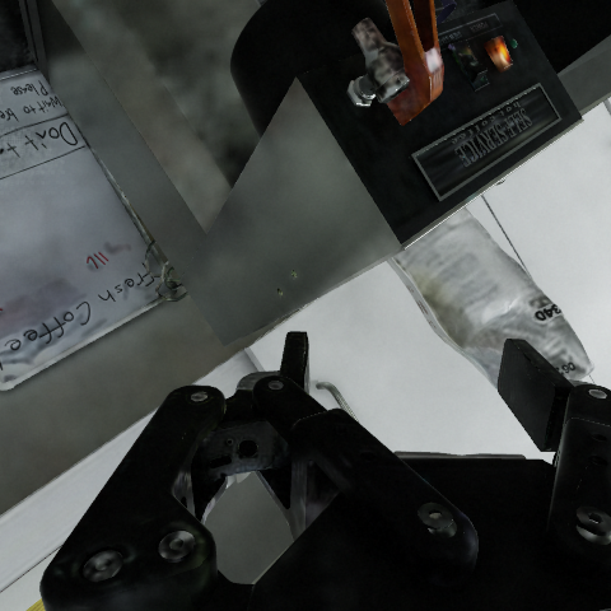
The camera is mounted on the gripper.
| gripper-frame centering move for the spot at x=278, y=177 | 2.3 inches left / 2.1 inches up. |
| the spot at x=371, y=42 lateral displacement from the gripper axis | 0.2 inches left. |
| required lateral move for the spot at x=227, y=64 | Left. |
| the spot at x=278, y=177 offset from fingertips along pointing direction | 6.2 inches. |
